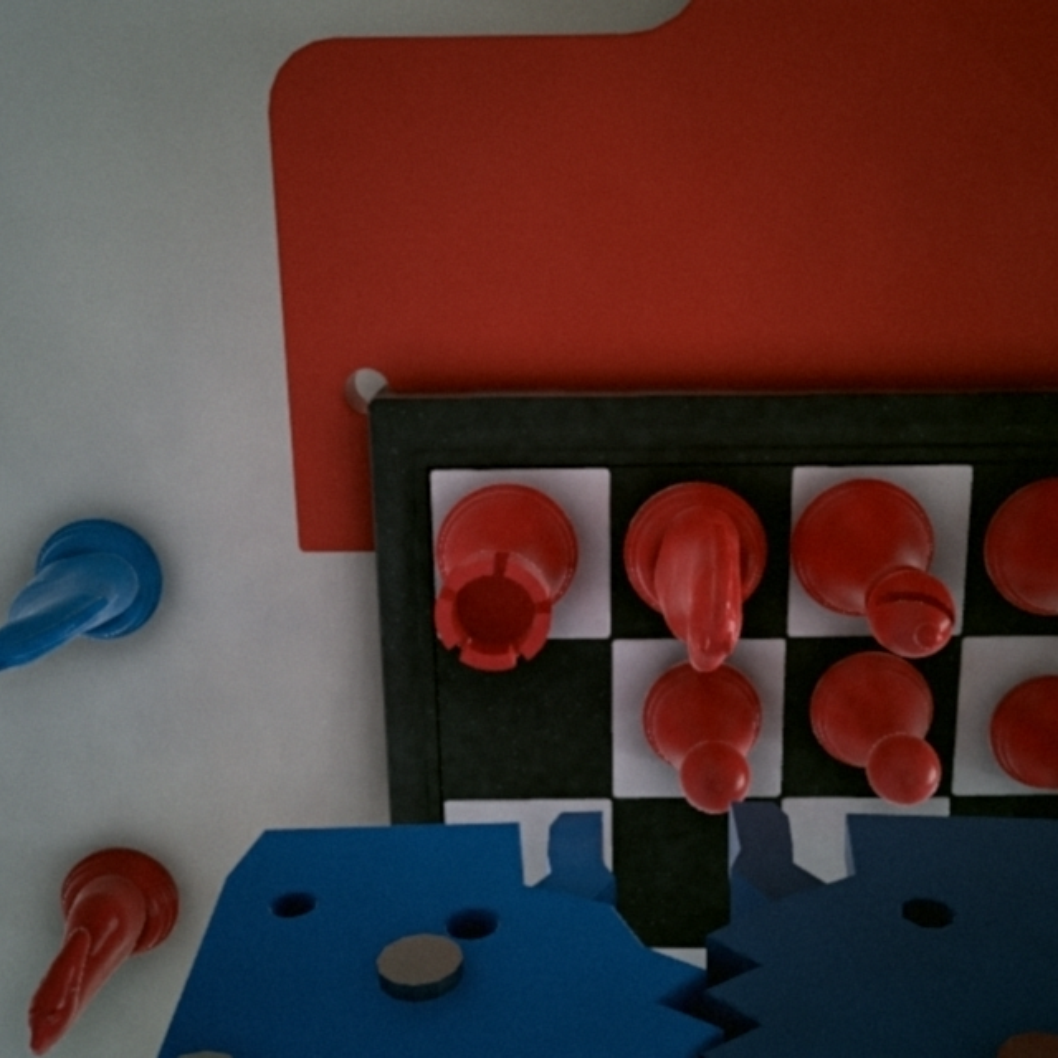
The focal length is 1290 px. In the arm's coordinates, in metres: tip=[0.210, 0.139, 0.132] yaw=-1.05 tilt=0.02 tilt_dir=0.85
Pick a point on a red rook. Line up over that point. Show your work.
Red rook: at (488, 533)
Where the gripper would land: (576, 715)
Gap right in the image ≈ -0.010 m
Gap up in the image ≈ 0.027 m
Image right, in the arm's axes = (cos(yaw), sin(yaw)) = (cos(-1.05), sin(-1.05)) = (0.498, -0.867)
Image up, in the arm's axes = (-sin(yaw), cos(yaw)) = (0.867, 0.498)
Move = gap right × image right + gap up × image up = -0.010 × (0.498, -0.867) + 0.027 × (0.867, 0.498) = (0.018, 0.022) m
Target = tip + move = (0.210, 0.139) + (0.018, 0.022) = (0.228, 0.161) m
Length of the move = √(0.018² + 0.022²) = 0.028 m
Lined up before moving (within 0.02 m)? 0.028 ≥ 0.02, so no
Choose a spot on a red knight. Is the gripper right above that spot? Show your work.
Red knight: at (134, 910)
Where the gripper would land: (576, 715)
Gap right in the image ≈ -0.061 m
Gap up in the image ≈ -0.033 m
Image right, in the arm's axes = (cos(yaw), sin(yaw)) = (cos(-1.05), sin(-1.05)) = (0.498, -0.867)
Image up, in the arm's axes = (-sin(yaw), cos(yaw)) = (0.867, 0.498)
Move = gap right × image right + gap up × image up = -0.061 × (0.498, -0.867) + (-0.033) × (0.867, 0.498) = (-0.059, 0.036) m
Target = tip + move = (0.210, 0.139) + (-0.059, 0.036) = (0.151, 0.175) m
Length of the move = √((-0.059)² + 0.036²) = 0.069 m
Lined up (within 0.02 m)? 0.069 ≥ 0.02, so no
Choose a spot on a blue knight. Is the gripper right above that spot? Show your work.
Blue knight: at (101, 571)
Where the gripper would land: (576, 715)
Gap right in the image ≈ -0.061 m
Gap up in the image ≈ 0.016 m
Image right, in the arm's axes = (cos(yaw), sin(yaw)) = (cos(-1.05), sin(-1.05)) = (0.498, -0.867)
Image up, in the arm's axes = (-sin(yaw), cos(yaw)) = (0.867, 0.498)
Move = gap right × image right + gap up × image up = -0.061 × (0.498, -0.867) + 0.016 × (0.867, 0.498) = (-0.017, 0.061) m
Target = tip + move = (0.210, 0.139) + (-0.017, 0.061) = (0.193, 0.200) m
Length of the move = √((-0.017)² + 0.061²) = 0.063 m
Lined up (within 0.02 m)? 0.063 ≥ 0.02, so no
